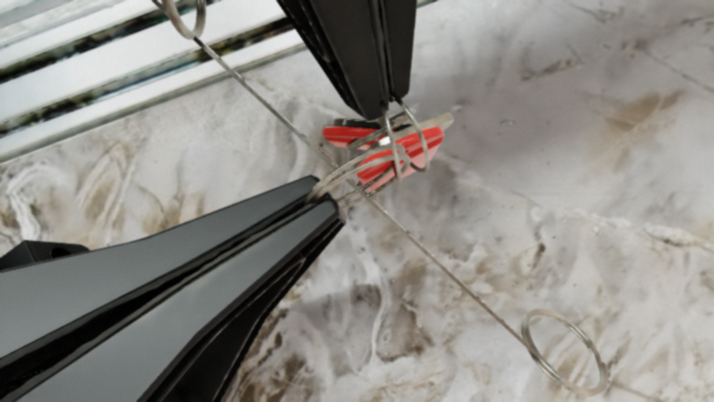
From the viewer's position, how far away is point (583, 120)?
198 mm

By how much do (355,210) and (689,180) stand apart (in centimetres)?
19.4

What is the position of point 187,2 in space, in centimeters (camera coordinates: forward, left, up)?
(20.8, 10.3, 12.0)

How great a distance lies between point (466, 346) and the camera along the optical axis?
0.21 m

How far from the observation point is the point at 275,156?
0.20 metres

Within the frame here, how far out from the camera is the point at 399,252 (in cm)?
20.6

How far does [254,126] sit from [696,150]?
0.26 metres

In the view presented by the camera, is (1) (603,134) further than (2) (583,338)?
Yes

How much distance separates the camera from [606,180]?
0.20m

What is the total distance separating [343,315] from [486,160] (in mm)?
126

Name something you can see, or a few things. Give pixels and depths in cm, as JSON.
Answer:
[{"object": "grey key holder", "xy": [196, 32], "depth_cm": 7.2}]

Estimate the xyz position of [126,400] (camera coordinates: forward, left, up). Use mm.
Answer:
(48, 32, -28)

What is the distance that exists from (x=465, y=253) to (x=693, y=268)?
133mm

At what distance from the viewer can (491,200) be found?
202mm

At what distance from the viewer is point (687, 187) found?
0.20 metres

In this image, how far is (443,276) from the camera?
206 millimetres

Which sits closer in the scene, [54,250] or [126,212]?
[54,250]
